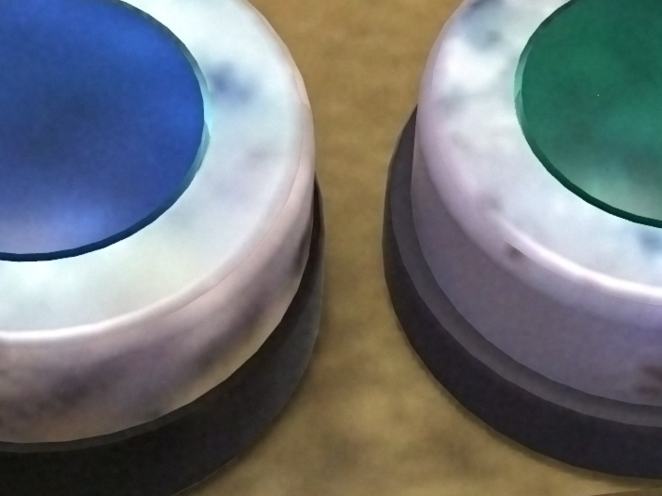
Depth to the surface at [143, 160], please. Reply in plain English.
In camera coordinates, the surface at [143, 160] has a depth of 31.6 centimetres.
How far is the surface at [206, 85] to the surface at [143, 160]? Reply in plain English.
Between the surface at [206, 85] and the surface at [143, 160], the distance is 1.6 centimetres.
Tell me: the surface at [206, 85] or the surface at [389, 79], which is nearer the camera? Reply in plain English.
In this photo, of the surface at [206, 85] and the surface at [389, 79], the one closer to the camera is the surface at [206, 85].
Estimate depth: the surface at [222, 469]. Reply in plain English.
Measured from the camera, the surface at [222, 469] is 33.8 centimetres away.
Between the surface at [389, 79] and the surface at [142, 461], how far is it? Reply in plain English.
The segment joining the surface at [142, 461] and the surface at [389, 79] has a length of 8.1 centimetres.
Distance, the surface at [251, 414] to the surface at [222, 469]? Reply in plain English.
The real-world distance between the surface at [251, 414] and the surface at [222, 469] is approximately 1.1 centimetres.
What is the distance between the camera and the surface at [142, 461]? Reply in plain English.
From where the picture was taken, the surface at [142, 461] is about 32.3 centimetres away.
